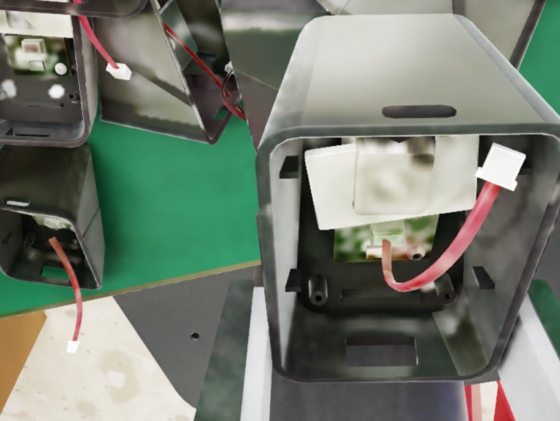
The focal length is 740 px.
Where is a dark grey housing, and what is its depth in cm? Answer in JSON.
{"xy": [425, 122], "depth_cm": 8.9}
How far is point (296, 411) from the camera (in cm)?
40.9
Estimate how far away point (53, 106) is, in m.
0.230
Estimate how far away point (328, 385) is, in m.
0.418
